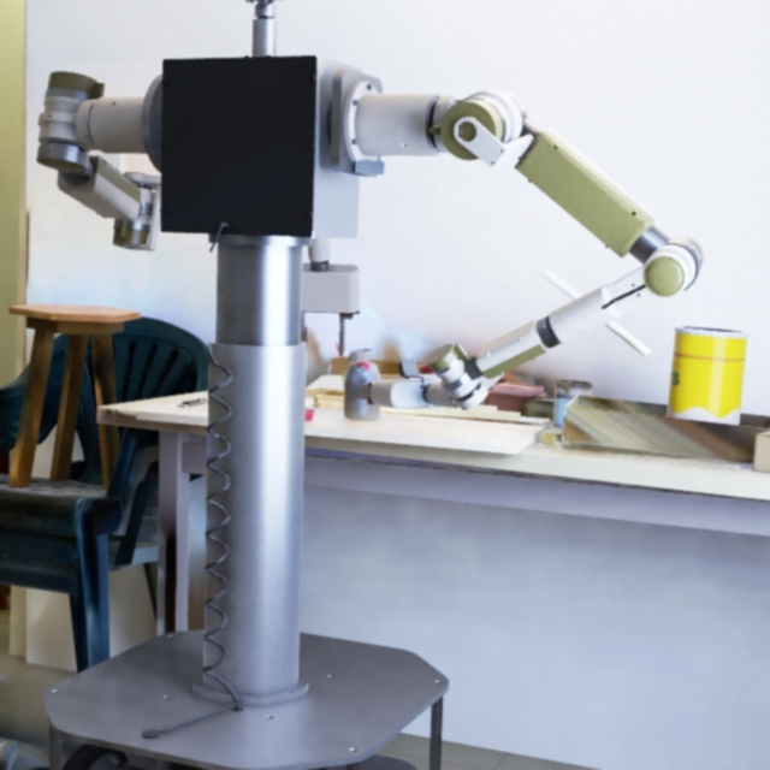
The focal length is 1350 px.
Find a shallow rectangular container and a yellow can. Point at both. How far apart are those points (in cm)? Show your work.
Shallow rectangular container: at (680, 434), depth ≈ 230.1 cm
Yellow can: at (711, 398), depth ≈ 230.0 cm
Difference across the image ≈ 8.1 cm
Depth difference = 230.1 - 230.0 = 0.1 cm
Total distance = √(difference across the image² + depth difference²) = √(8.1² + 0.1²) = 8.1 cm
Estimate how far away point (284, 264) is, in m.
2.105
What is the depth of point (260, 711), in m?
2.122
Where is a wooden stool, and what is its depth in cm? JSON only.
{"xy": [54, 315], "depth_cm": 283.6}
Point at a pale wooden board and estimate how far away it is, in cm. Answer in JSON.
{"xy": [433, 433], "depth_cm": 233.9}
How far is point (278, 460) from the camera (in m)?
2.126
